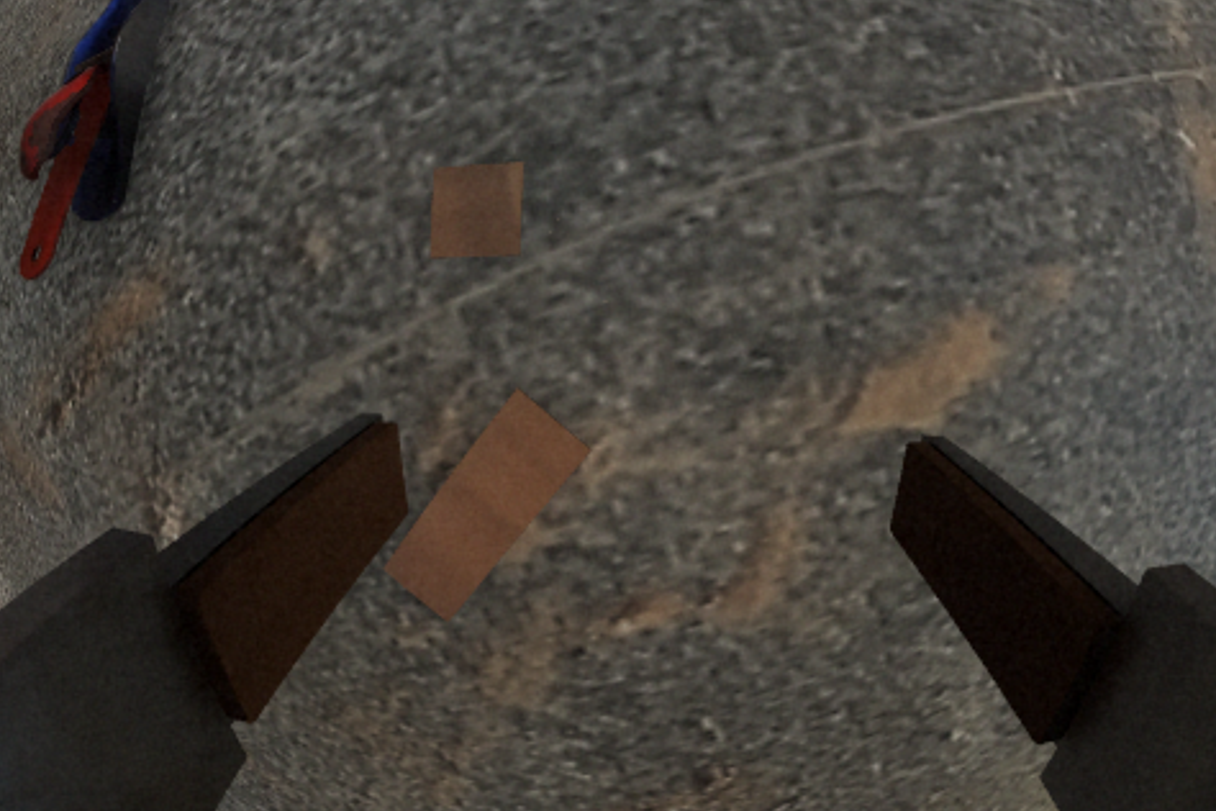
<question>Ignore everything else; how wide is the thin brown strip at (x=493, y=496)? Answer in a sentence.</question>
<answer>The true width of the thin brown strip at (x=493, y=496) is 3.1 cm.</answer>
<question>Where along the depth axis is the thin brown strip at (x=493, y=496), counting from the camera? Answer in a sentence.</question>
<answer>The thin brown strip at (x=493, y=496) is at a depth of 18.5 cm.</answer>
